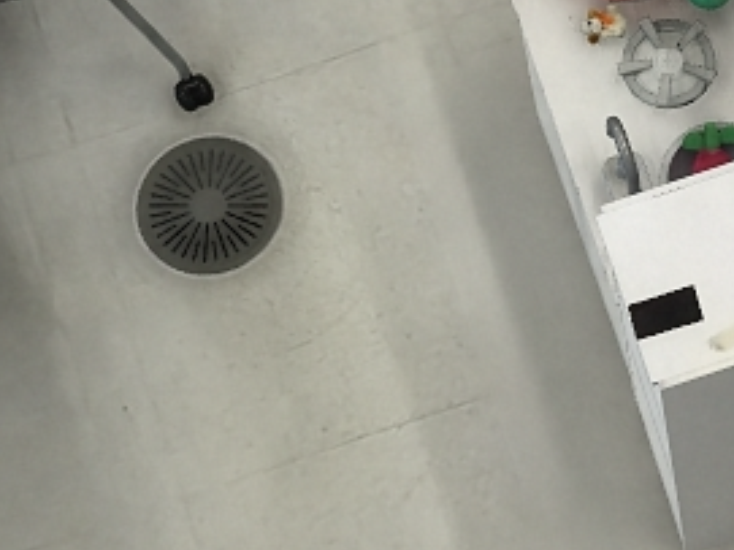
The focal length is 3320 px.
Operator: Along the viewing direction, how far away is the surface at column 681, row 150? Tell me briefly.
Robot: 4.62 m, roughly.
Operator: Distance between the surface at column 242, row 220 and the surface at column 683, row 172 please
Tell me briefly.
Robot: 0.80 m
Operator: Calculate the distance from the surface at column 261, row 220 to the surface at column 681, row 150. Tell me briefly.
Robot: approx 0.79 m
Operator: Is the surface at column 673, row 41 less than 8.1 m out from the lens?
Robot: Yes
